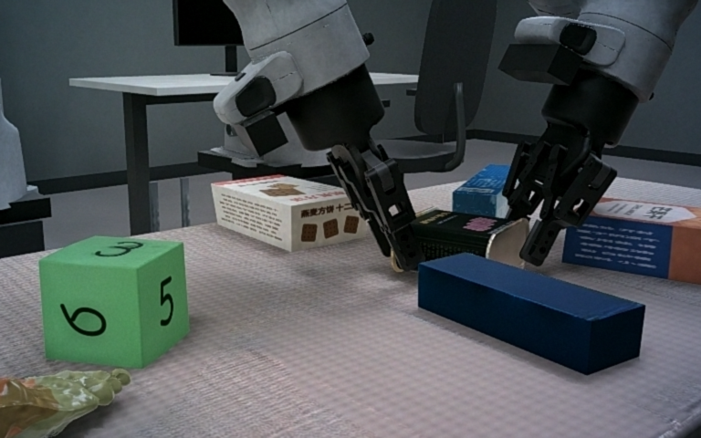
What's the span of the plain dark blue box at (568, 332) along its longest direction? 16.8 centimeters
What gripper opening do I need for the green die? 9.4 centimeters
please estimate depth for the green die 50.8 centimeters
